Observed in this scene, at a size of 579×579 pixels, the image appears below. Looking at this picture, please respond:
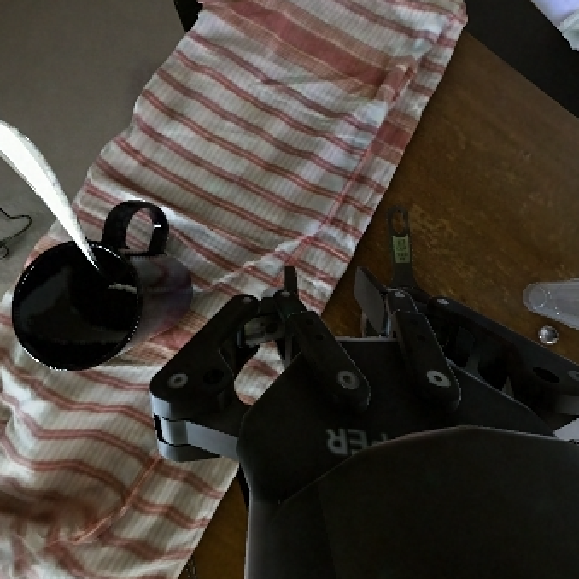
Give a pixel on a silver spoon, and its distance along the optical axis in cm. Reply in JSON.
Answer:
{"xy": [48, 183], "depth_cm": 11.8}

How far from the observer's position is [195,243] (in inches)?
10.07

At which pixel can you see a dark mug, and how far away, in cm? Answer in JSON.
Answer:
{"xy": [64, 298], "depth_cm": 19.7}

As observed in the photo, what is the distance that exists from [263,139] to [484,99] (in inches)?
10.42

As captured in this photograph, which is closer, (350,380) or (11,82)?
(350,380)

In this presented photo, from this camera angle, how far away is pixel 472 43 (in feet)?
0.82

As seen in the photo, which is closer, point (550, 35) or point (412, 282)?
point (412, 282)

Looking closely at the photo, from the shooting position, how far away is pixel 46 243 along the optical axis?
0.799 feet

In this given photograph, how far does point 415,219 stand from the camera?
0.917 feet

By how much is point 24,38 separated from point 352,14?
1.51 metres

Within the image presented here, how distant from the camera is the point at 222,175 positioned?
0.810 ft

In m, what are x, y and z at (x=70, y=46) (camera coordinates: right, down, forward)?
(-0.916, -1.030, 0.850)

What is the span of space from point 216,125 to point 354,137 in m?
0.15

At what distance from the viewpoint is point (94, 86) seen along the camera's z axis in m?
0.89

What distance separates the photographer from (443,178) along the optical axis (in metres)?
0.27

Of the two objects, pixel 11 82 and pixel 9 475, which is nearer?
pixel 9 475

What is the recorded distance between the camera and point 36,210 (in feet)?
3.14

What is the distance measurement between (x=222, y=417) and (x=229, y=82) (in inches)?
11.92

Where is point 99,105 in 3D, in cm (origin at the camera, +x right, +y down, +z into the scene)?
(-79.2, -79.1, 90.1)
